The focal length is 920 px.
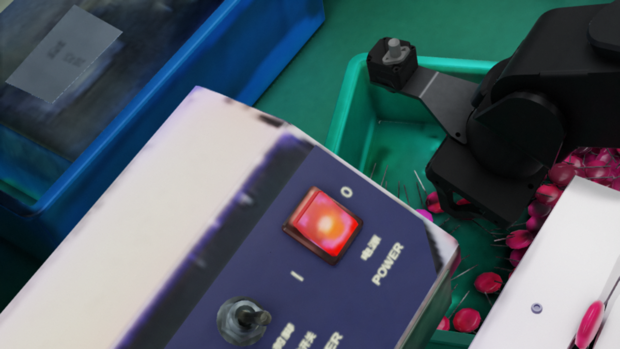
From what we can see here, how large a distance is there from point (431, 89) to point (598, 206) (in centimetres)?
23.4

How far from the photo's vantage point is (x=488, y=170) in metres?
0.588

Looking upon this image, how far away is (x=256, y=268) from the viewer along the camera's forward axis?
34.8 cm

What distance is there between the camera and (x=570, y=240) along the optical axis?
0.374 metres

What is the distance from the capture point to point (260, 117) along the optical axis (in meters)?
0.378

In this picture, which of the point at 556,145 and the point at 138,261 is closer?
the point at 138,261

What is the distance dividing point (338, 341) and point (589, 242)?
4.41 inches

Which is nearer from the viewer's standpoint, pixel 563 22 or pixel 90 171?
pixel 563 22

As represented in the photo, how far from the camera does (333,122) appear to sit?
69.1 cm

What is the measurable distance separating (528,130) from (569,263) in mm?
163

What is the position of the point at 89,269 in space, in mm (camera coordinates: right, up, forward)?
(-83, -36, 347)

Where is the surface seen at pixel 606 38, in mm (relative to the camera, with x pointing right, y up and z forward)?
(149, 69, 461)

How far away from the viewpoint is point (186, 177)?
1.199 feet

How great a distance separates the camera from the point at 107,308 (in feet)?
1.100

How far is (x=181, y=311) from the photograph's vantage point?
33.6 centimetres

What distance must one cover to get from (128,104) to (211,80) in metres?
0.094

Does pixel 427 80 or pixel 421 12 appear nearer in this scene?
pixel 427 80

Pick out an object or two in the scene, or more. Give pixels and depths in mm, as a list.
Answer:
- toggle switch (244, 316): 330 mm
- red power switch (315, 221): 354 mm
